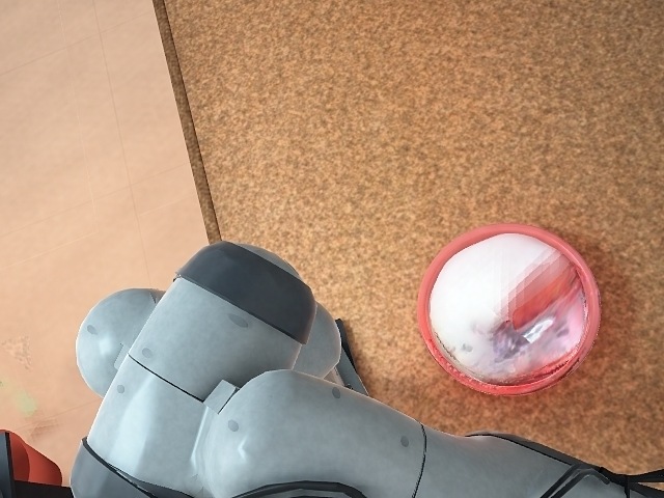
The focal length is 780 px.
Input: Give me the width of the red basin at <519, 228>, please.
Output: 25.4 cm
Input: Please report the distance between the lens and the red basin at <519, 228>.
Output: 114.7 cm
